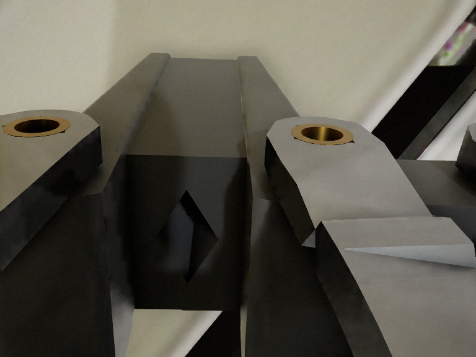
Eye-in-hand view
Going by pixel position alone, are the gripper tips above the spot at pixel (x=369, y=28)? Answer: no
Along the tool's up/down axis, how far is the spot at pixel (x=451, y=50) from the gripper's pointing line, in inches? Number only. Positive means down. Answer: -0.2
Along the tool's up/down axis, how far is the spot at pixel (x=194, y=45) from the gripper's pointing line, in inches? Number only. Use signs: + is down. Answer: -0.4
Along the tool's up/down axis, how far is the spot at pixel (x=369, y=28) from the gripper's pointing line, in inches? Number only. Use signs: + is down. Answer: -0.6
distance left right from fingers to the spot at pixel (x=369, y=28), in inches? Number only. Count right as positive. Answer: +1.4
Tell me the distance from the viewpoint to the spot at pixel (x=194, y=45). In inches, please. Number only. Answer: 4.8
